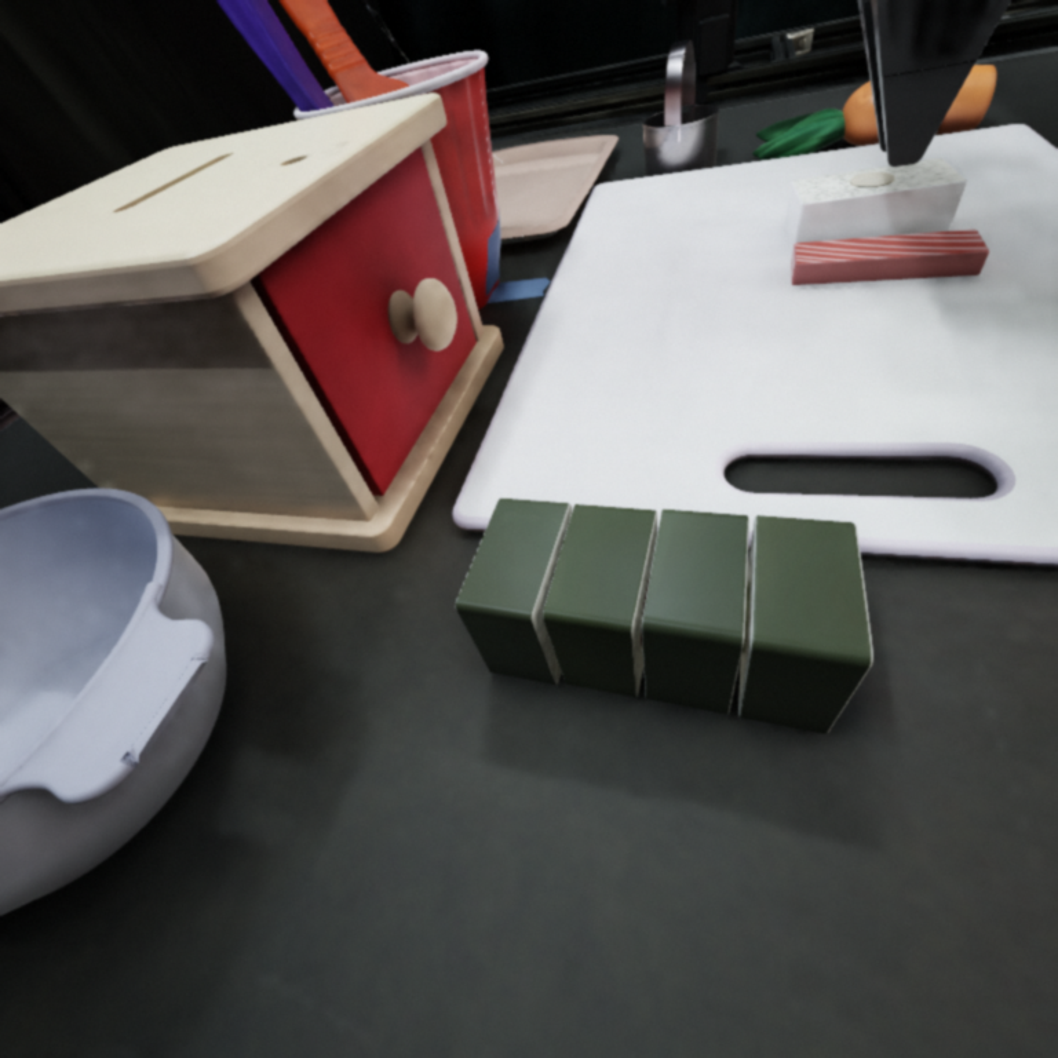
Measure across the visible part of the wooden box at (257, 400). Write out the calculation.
Physical size ≈ 17.0 cm
Endpoints: (203, 140), (288, 545)
Apparent size = √((288 − 203)² + (545 − 140)²) = 414 px
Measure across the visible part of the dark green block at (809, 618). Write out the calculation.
Physical size ≈ 5.0 cm
Endpoints: (801, 730), (817, 519)
Apparent size = √((817 − 801)² + (730 − 519)²) = 212 px
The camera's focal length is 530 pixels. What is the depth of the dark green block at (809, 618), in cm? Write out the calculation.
Distance = focal length × physical size / apparent size = 530 × 5.0 / 212 = 12.5 cm
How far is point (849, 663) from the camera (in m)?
0.10
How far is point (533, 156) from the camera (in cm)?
50.5
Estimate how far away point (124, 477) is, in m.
0.21
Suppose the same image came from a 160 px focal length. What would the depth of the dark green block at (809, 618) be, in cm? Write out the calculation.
Distance = focal length × physical size / apparent size = 160 × 5.0 / 212 = 3.8 cm
